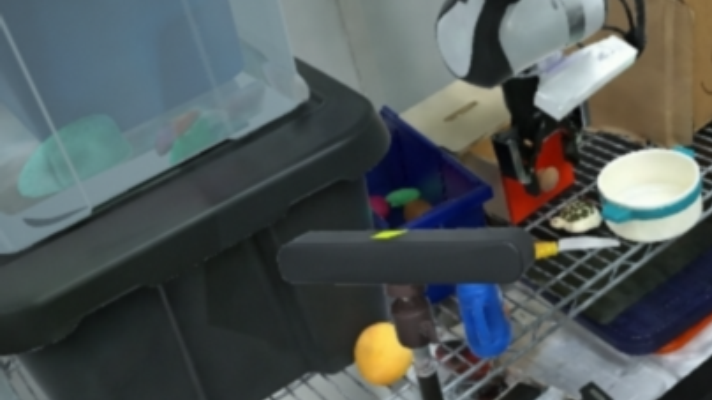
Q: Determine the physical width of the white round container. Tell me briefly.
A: 0.12 m, roughly.
